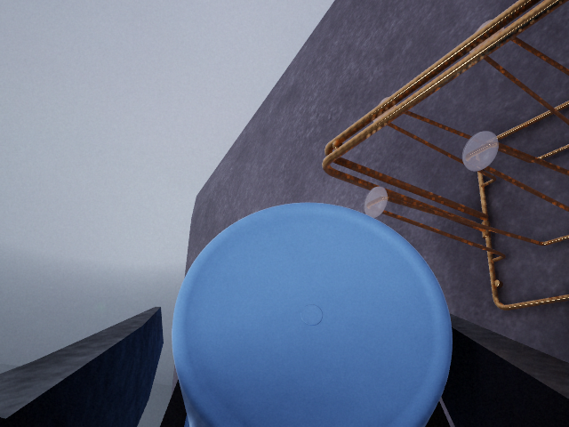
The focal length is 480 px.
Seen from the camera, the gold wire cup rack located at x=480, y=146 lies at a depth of 236 millimeters.
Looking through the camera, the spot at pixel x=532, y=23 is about 197 millimeters away.
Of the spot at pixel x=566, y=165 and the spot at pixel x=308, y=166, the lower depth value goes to the spot at pixel x=566, y=165.
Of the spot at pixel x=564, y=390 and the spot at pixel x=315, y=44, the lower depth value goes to the spot at pixel x=564, y=390.
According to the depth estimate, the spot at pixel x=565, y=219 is 341 millimeters from the camera.
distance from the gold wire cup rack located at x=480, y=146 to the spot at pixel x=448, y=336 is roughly 169 millimeters
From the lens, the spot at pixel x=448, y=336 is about 91 millimeters away.
